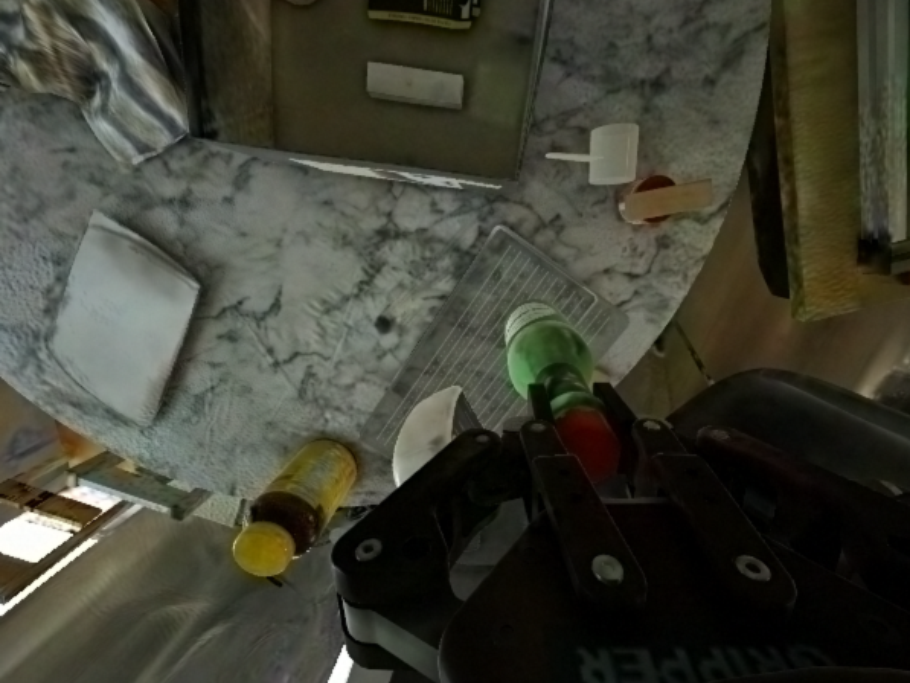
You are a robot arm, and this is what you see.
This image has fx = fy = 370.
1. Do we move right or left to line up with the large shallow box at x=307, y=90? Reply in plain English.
For alignment with the large shallow box at x=307, y=90, the direction of travel is left.
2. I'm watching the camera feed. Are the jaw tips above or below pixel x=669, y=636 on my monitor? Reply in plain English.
In the picture, the jaw tips are above pixel x=669, y=636.
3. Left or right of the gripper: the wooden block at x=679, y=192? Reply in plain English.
To center on the wooden block at x=679, y=192, the arm must translate right.
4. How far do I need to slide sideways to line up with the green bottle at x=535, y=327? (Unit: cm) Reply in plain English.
The lateral offset of the green bottle at x=535, y=327 from the gripper fingertips is 0.9 cm to the left.
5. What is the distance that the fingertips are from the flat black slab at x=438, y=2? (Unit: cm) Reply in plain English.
The distance separating the flat black slab from the fingertips is 41.1 cm.
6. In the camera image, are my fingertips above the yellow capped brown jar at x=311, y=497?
Yes.
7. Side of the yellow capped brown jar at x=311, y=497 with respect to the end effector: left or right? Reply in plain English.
For alignment with the yellow capped brown jar at x=311, y=497, the direction of travel is left.
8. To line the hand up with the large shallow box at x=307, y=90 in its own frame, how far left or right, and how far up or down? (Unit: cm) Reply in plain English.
To line the gripper up with the large shallow box at x=307, y=90 in its own frame, it should move 22.9 cm to the left and 21.4 cm up.
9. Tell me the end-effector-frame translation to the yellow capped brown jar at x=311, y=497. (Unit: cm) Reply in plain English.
The TCP reaches the yellow capped brown jar at x=311, y=497 after a tool-frame translation of 22.9 cm to the left, 20.4 cm down and 18.2 cm forward.
